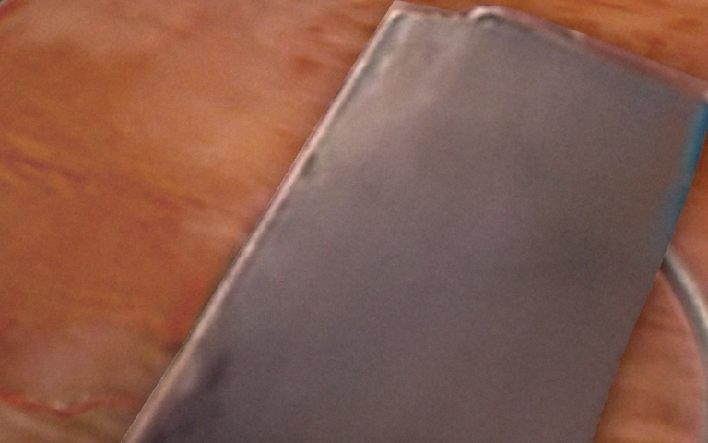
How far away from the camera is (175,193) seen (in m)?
0.143

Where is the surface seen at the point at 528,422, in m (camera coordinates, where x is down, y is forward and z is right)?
(0.031, 0.115, 0.027)

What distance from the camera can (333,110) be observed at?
0.148 m

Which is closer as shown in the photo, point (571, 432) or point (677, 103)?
point (571, 432)

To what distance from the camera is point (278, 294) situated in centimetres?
12.8

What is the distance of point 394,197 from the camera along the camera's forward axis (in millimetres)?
133

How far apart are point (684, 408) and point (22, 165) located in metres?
0.128

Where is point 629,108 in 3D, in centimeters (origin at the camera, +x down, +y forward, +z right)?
(-2.1, 14.0, 5.2)

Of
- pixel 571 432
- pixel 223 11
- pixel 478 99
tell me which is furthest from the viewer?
pixel 223 11

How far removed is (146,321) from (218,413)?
0.93 inches

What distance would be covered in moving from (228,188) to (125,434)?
49mm

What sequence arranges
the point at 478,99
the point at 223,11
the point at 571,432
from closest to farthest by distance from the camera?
1. the point at 571,432
2. the point at 478,99
3. the point at 223,11

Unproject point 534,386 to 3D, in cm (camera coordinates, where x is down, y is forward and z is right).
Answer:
(2.6, 11.8, 2.9)

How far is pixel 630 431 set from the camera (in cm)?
11.8

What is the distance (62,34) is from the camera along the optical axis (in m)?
0.159

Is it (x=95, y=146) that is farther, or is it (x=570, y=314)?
(x=95, y=146)

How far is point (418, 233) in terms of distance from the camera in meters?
0.129

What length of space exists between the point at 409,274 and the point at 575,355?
1.18 inches

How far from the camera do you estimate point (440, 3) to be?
16.1 centimetres

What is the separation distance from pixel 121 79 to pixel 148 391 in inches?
2.63

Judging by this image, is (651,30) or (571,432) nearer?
(571,432)

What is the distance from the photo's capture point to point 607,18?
0.513 feet
